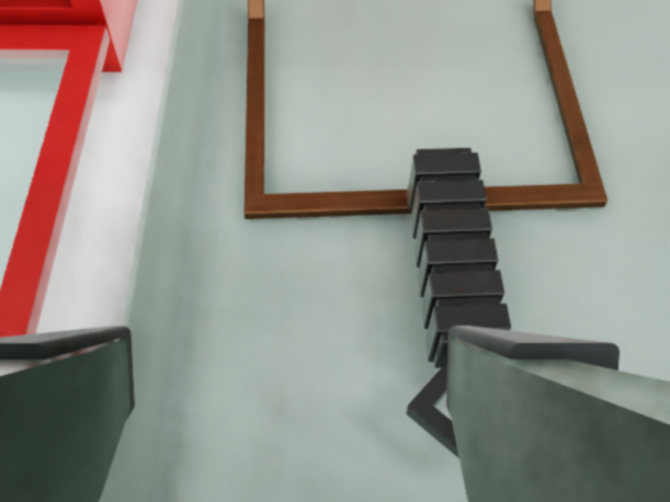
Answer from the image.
the depth at the black utensil at 450,276? -> Roughly 146 mm
In this picture, how far from the camera is the surface at 372,498? -> Roughly 155 mm
Need to know the nearer one: the surface at 625,357 or the surface at 263,29. -> The surface at 625,357
Need to know the nearer one: the surface at 613,297 or the surface at 61,400. -> The surface at 61,400
The surface at 601,217 — depth? -> Roughly 193 mm
